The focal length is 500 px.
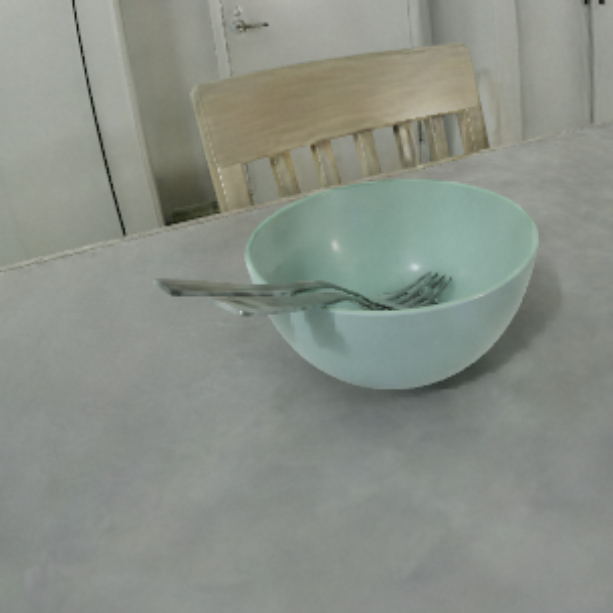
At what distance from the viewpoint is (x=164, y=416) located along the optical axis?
26.1 centimetres

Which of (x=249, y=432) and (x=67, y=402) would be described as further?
(x=67, y=402)

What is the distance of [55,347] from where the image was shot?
0.32m

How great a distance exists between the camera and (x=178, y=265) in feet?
1.35

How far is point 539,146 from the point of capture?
0.55 meters

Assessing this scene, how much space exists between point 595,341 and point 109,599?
0.894 feet

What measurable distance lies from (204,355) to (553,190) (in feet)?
1.17

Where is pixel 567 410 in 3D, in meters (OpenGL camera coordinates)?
(0.126, -0.056, -0.222)

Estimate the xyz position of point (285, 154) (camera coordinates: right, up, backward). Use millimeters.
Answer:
(-25, 174, -557)

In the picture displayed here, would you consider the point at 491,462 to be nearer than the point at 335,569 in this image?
No

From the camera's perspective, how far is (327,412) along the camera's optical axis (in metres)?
0.25

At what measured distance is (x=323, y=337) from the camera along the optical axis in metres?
0.21

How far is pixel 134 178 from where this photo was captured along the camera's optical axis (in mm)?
1582

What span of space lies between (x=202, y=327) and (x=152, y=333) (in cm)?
3.5

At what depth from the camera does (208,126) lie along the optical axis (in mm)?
501

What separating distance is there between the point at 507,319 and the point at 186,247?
1.004ft

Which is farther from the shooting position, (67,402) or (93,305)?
(93,305)

